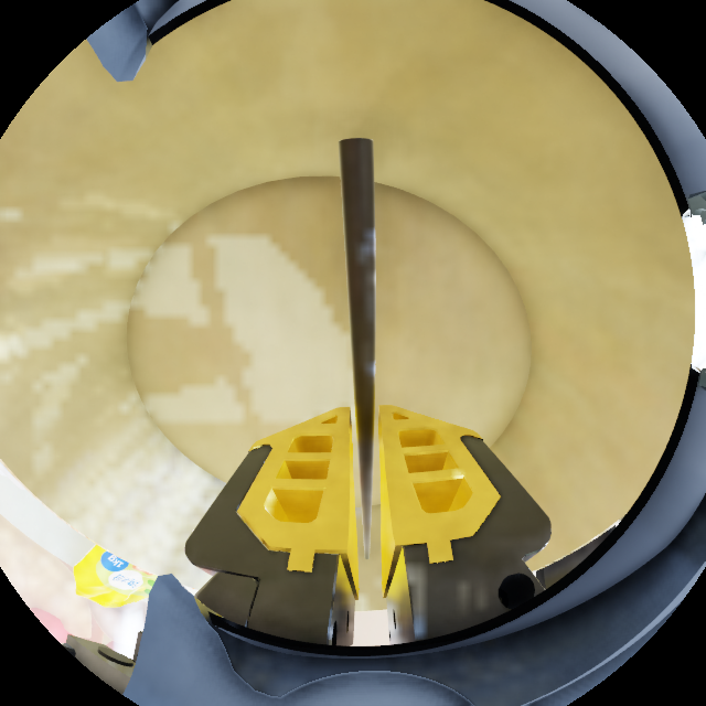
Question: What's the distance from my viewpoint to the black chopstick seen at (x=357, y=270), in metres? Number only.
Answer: 0.062

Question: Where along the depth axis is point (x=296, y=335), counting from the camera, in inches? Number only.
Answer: 5.1

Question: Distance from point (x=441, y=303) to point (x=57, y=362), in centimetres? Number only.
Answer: 18.5

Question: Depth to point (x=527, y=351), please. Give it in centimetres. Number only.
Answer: 13.8

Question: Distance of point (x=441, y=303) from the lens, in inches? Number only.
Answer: 4.8

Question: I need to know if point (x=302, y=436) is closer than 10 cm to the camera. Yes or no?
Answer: Yes

